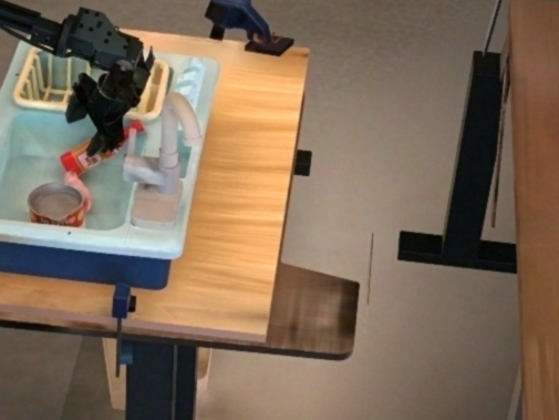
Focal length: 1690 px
Operator: Is the gray faucet spout located at (174, 101) nearer the camera than the point at (45, 64), or is it the reverse?
Robot: gray faucet spout located at (174, 101)
Operator: How far would I have to move to get from the blue clamp located at (122, 301) to the yellow dish rack located at (23, 103) in a straight line (metres)? Leave out the unit.
Robot: 0.3
Operator: What's the camera's distance to the yellow dish rack located at (23, 103) (metres)? Leave out the unit.
Robot: 2.1
Operator: Looking at this photo, what's the depth of the point at (62, 63) (metres)? Leave out the unit.
Robot: 2.2
Operator: Looking at this photo, what's the depth of the blue clamp located at (122, 301) (metres)? Leave out the unit.
Robot: 1.9
Operator: Would you say the point at (162, 349) sits under 1.6 m away from the camera?
Robot: no
